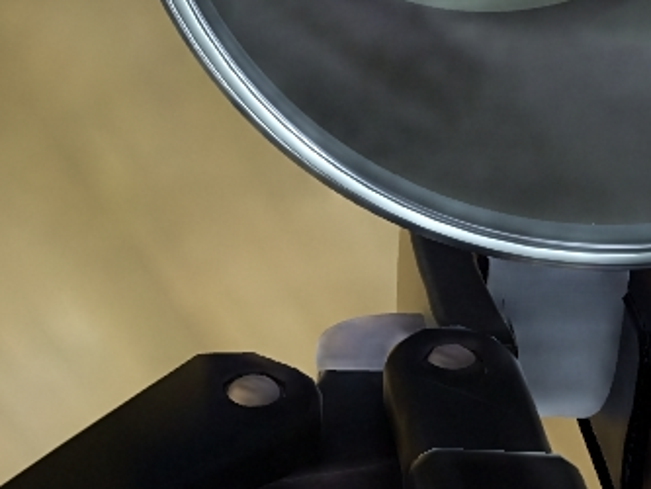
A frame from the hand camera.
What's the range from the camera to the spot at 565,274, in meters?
about 0.140 meters

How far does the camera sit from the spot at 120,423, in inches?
about 4.4 inches

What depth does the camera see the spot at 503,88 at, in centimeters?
about 16.4 centimeters

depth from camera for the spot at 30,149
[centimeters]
about 22.1 centimeters

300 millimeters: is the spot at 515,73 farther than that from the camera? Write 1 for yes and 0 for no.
0

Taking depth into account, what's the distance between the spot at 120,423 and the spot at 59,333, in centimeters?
about 12.7 centimeters

